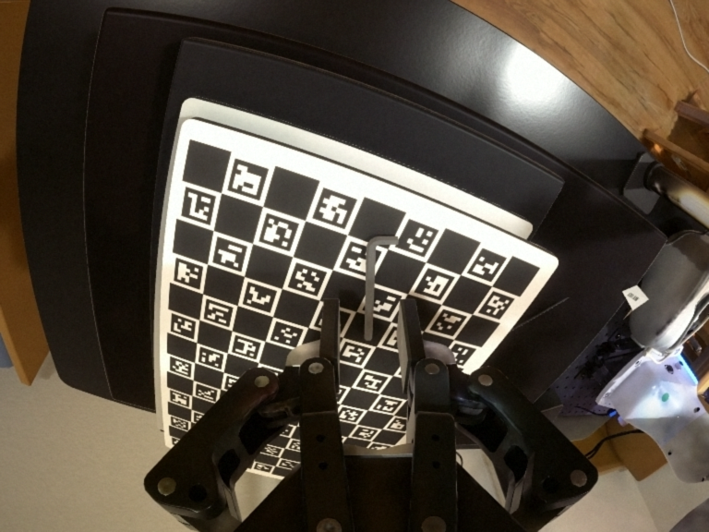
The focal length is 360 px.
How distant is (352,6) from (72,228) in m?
0.326

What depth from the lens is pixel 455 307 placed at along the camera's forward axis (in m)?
0.183

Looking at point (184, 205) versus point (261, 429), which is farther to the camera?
point (184, 205)

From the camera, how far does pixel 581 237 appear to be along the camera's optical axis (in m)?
0.242

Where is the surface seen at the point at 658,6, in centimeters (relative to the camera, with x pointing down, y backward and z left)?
(-97.4, -73.2, -114.4)

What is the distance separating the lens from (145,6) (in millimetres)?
186

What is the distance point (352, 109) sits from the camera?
154mm

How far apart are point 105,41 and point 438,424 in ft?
0.763

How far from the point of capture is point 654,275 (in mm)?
370

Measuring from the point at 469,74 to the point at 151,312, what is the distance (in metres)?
0.294

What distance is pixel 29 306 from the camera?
0.667 meters

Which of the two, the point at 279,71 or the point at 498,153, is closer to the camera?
the point at 279,71

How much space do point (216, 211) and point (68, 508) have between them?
99.6 centimetres

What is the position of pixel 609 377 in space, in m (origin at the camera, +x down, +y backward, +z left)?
(0.194, -0.491, -0.444)

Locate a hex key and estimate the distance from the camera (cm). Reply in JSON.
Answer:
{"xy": [367, 322], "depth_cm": 18.3}

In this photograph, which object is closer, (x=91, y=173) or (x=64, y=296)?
(x=91, y=173)

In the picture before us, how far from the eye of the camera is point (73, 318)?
0.343m

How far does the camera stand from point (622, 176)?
313mm
